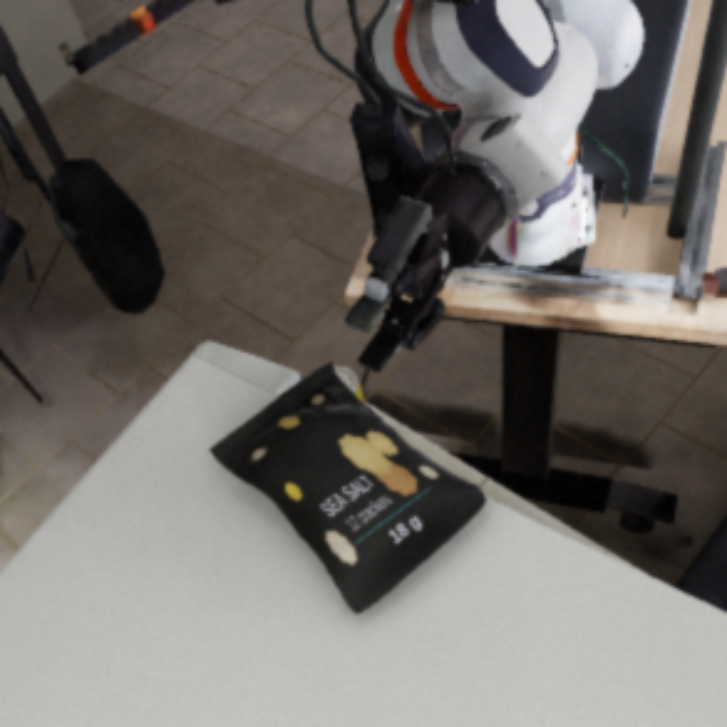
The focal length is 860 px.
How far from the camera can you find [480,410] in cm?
219.4

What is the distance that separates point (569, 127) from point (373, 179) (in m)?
0.175

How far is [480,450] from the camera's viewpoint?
2121 mm

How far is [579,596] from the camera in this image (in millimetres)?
577

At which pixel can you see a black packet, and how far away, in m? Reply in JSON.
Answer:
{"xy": [338, 480], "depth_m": 0.609}

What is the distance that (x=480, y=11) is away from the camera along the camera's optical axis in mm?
730

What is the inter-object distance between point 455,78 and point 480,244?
14.3 cm

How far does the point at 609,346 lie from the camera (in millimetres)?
2263

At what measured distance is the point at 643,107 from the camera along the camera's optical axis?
1.421 meters

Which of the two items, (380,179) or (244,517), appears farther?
(380,179)

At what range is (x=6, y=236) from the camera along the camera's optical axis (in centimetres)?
222.5

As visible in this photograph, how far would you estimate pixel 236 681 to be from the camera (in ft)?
1.863

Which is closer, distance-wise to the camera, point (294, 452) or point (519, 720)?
point (519, 720)

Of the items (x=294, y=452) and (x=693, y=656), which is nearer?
(x=693, y=656)

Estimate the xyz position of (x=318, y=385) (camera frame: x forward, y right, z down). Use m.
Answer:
(0.694, -0.036, 0.019)

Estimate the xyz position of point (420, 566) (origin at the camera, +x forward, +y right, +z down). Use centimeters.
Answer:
(60.5, 4.1, 14.5)

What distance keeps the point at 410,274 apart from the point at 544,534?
0.233 metres

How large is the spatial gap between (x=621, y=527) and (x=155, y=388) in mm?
1282
